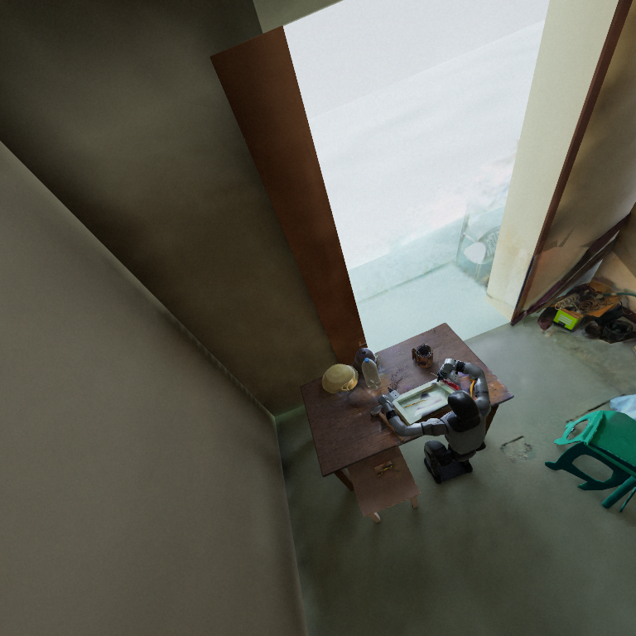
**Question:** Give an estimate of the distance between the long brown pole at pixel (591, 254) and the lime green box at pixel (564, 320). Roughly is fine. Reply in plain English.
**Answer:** Somewhere around 62 cm.

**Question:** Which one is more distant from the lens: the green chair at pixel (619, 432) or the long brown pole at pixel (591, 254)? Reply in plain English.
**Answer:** The long brown pole.

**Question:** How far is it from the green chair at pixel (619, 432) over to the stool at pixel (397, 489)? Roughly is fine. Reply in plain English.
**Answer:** About 142 cm.

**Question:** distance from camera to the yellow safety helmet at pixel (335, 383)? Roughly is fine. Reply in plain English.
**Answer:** About 198 cm.

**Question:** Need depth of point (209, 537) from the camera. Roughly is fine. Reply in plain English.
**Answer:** It's roughly 130 cm from the lens.

